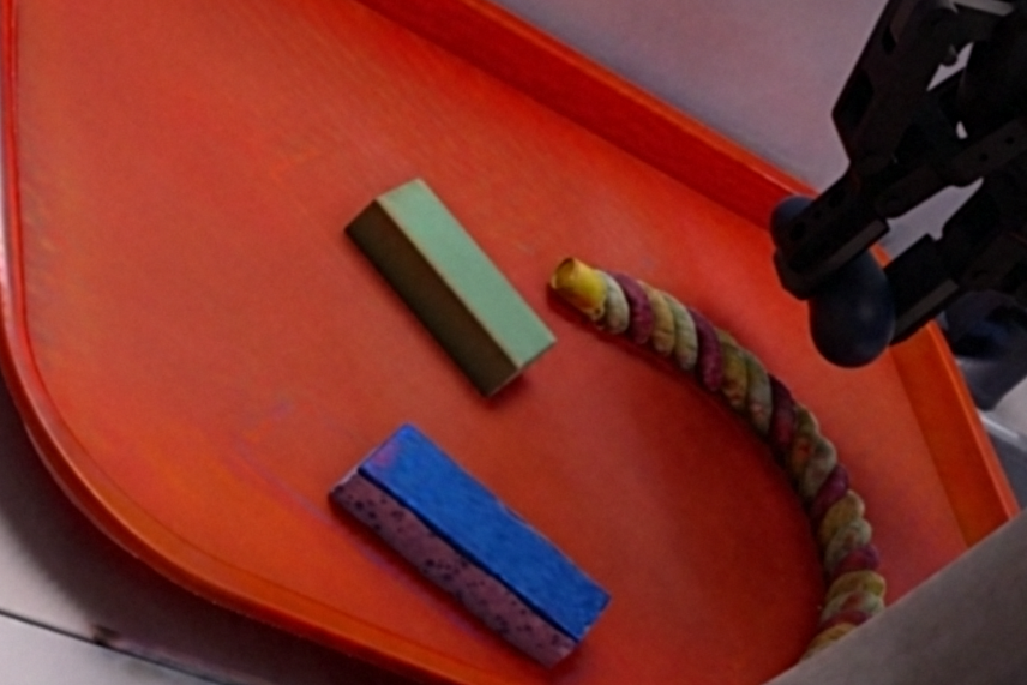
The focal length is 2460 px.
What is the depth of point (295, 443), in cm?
58.9
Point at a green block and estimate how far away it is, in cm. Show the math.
Pixel: (469, 337)
Edge pixels: (376, 198), (523, 371)
Span in pixels = √((523 − 376)² + (371 − 198)²) = 227 px
Physical span ≈ 6.1 cm
Depth = focal length × physical span / span in pixels = 2460 × 6.1 / 227 = 66.1 cm
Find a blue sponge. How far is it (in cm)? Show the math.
Pixel: (490, 553)
Edge pixels: (366, 456), (581, 638)
Span in pixels = √((581 − 366)² + (638 − 456)²) = 282 px
Physical span ≈ 6.9 cm
Depth = focal length × physical span / span in pixels = 2460 × 6.9 / 282 = 60.2 cm
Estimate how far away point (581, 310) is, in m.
0.730
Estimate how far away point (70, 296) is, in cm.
56.7
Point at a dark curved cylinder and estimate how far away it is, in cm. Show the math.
Pixel: (847, 306)
Edge pixels: (829, 281), (885, 349)
Span in pixels = √((885 − 829)² + (349 − 281)²) = 88 px
Physical span ≈ 2.7 cm
Depth = focal length × physical span / span in pixels = 2460 × 2.7 / 88 = 75.5 cm
